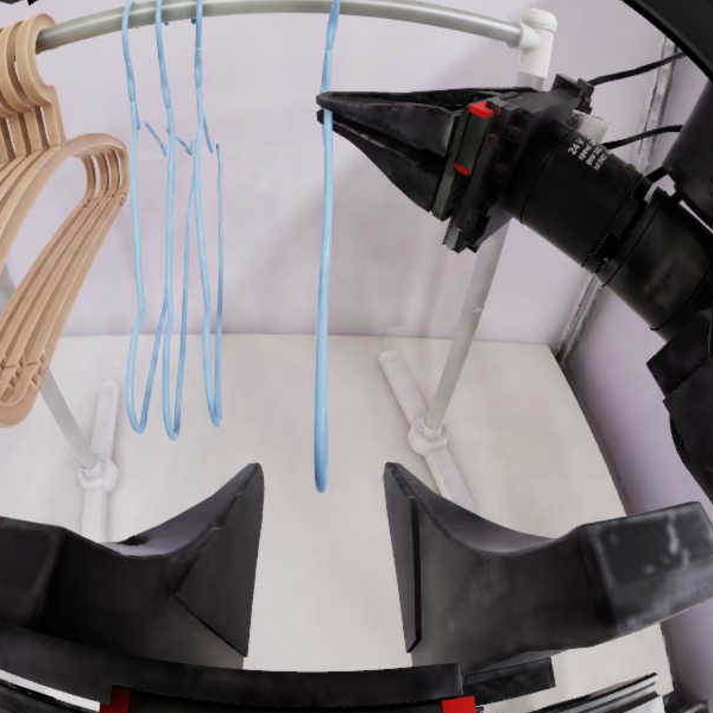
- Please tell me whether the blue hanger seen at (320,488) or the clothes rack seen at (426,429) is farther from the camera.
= clothes rack
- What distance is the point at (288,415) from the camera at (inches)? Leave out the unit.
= 25.0
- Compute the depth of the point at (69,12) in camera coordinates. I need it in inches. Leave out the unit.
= 13.4
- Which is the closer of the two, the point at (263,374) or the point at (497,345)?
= point at (263,374)
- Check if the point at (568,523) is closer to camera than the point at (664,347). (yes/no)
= No.
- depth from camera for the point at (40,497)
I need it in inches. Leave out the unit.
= 18.2
